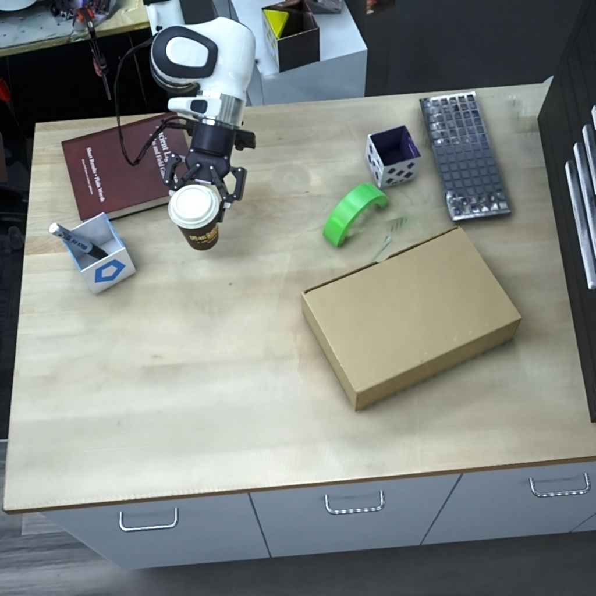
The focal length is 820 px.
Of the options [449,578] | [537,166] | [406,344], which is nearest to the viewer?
[406,344]

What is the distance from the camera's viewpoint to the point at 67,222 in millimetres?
1629

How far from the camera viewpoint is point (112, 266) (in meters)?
1.517

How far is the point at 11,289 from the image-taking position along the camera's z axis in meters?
2.560

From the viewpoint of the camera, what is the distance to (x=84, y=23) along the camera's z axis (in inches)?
73.62

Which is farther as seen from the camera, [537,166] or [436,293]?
[537,166]

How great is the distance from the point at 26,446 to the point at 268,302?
19.51 inches

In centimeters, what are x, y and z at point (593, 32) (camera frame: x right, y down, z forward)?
(49.3, -44.3, 137.4)

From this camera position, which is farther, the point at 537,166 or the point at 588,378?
the point at 537,166

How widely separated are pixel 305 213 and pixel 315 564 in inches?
40.33

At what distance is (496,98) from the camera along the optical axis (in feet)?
5.690

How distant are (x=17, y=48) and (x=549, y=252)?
124.4 centimetres

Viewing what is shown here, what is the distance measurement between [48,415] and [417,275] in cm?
69.7

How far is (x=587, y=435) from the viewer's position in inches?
55.38

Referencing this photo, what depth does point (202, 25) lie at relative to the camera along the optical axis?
1426mm

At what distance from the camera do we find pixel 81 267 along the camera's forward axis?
1.580m

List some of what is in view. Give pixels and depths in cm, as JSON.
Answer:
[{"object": "dark brown paper cup", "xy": [202, 237], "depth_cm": 148.1}, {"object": "brown cardboard box", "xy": [409, 307], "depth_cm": 142.9}]

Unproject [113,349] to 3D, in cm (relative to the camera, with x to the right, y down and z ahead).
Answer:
(-33.8, 9.4, 150.5)
